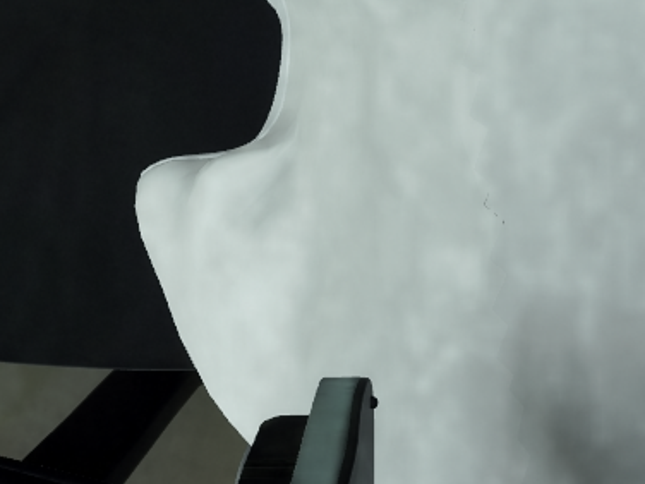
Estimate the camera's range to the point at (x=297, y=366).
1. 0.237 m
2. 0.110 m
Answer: 1
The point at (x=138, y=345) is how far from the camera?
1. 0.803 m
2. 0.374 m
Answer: 1
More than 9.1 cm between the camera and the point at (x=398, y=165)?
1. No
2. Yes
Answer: 2
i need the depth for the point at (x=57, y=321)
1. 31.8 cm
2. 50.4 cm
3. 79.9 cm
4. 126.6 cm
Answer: 3
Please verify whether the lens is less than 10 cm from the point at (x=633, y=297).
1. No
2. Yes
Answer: 1
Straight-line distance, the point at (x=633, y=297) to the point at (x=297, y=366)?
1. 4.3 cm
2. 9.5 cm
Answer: 2
